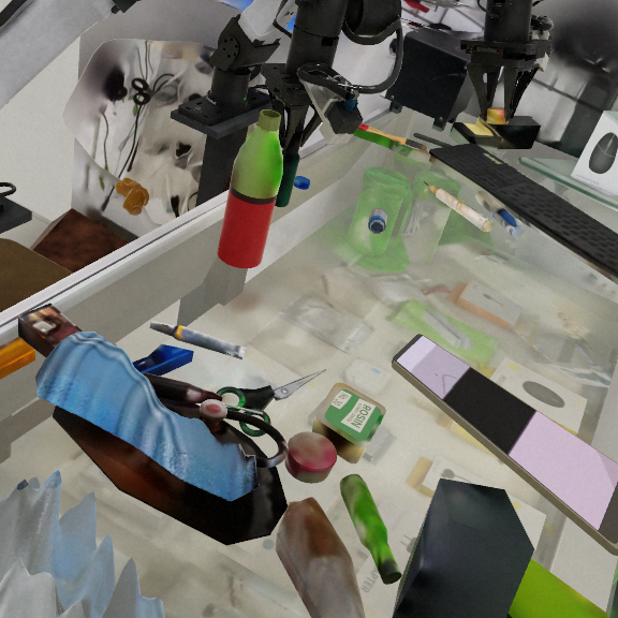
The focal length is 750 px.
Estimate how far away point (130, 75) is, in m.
1.889
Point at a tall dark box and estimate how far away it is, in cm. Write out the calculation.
Position in the image: (450, 548)
Opposite edges: (415, 540), (521, 581)
Apparent size = √((521 − 415)² + (581 − 540)²) = 114 px
Physical size ≈ 7.9 cm
Distance = focal length × physical size ÷ apparent size = 750 × 7.9 ÷ 114 = 52.0 cm
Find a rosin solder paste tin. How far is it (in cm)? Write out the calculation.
Position in the image: (344, 414)
Opposite edges: (319, 407), (372, 437)
Apparent size = √((372 − 319)² + (437 − 407)²) = 61 px
Physical size ≈ 5.6 cm
Distance = focal length × physical size ÷ apparent size = 750 × 5.6 ÷ 61 = 68.9 cm
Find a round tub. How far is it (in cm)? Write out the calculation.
Position in the image: (308, 447)
Opposite edges: (306, 482), (315, 433)
Apparent size = √((315 − 306)² + (482 − 433)²) = 50 px
Physical size ≈ 4.6 cm
Distance = focal length × physical size ÷ apparent size = 750 × 4.6 ÷ 50 = 69.0 cm
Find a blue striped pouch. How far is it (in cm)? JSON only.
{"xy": [166, 464], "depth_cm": 59.5}
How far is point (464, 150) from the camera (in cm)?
135.3
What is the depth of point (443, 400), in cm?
77.4
